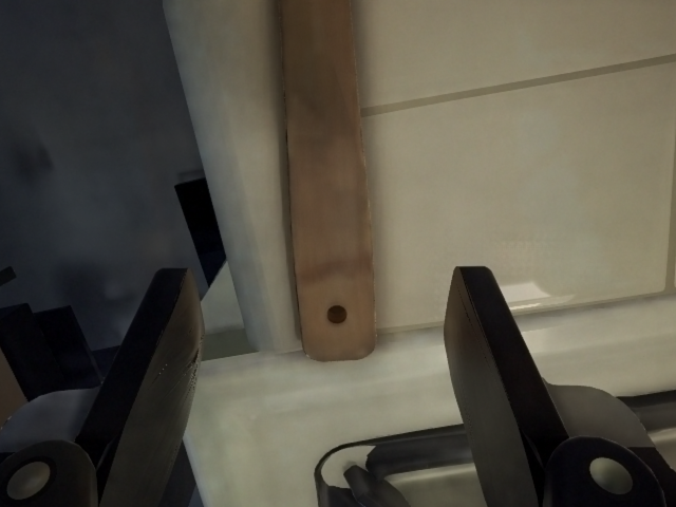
- Compare the depth of the wooden spoon at x=338, y=260 and the burner grate at x=409, y=448; which is closer to the camera?
- the wooden spoon
- Range to the point at x=625, y=262 in millimetres?
- 166 mm
- The point at x=85, y=279 is how far from the camera in millimetres?
- 1144 mm
- distance from camera to the point at x=18, y=339 in millimetres?
- 883 mm
- Distance of the point at x=173, y=62 from the lens in millimetres?
- 988 mm
- What's the distance from my viewpoint to the point at x=182, y=109 in millimetres?
- 1019 mm
